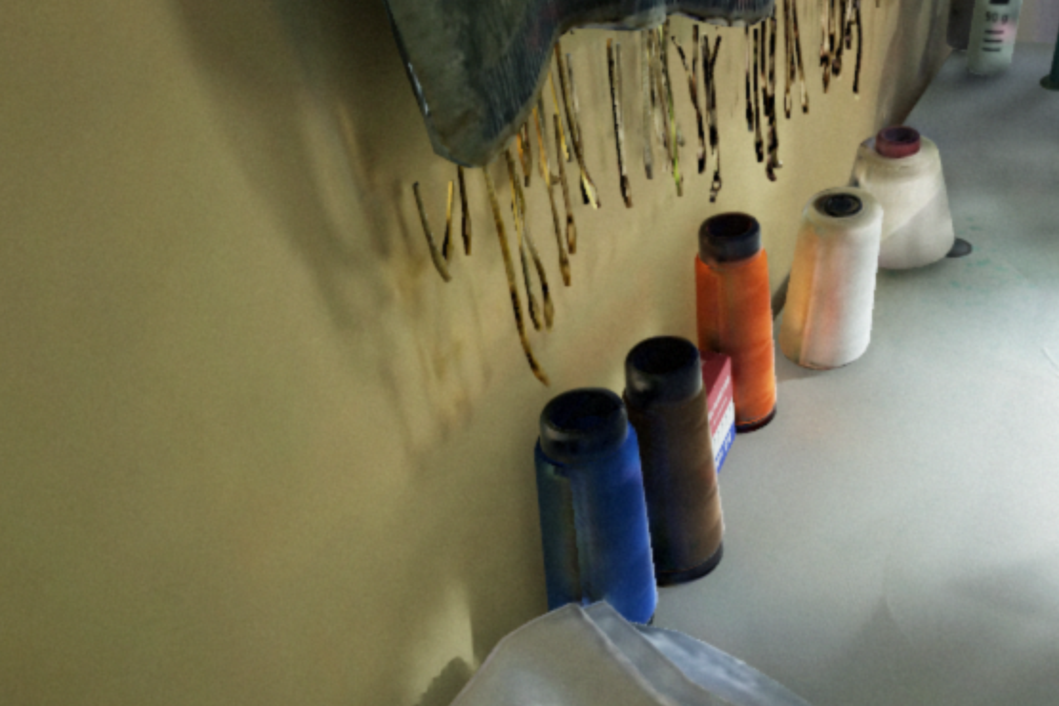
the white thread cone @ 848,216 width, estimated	5.0 centimeters
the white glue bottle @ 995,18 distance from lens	84.6 centimeters
